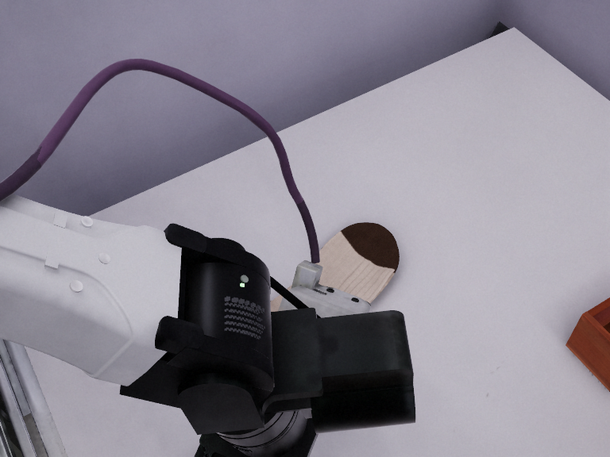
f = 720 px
[INFO] estimated depth of the spot at pixel (228, 293): 34 centimeters
[INFO] depth at the spot at pixel (557, 61): 91 centimeters
[INFO] range to the spot at pixel (12, 420): 65 centimeters
[INFO] the spot at pixel (228, 293) → the spot at pixel (12, 420) length: 41 centimeters
[INFO] lens-to-spot at pixel (202, 331) distance: 32 centimeters
[INFO] depth at the spot at pixel (345, 255): 72 centimeters
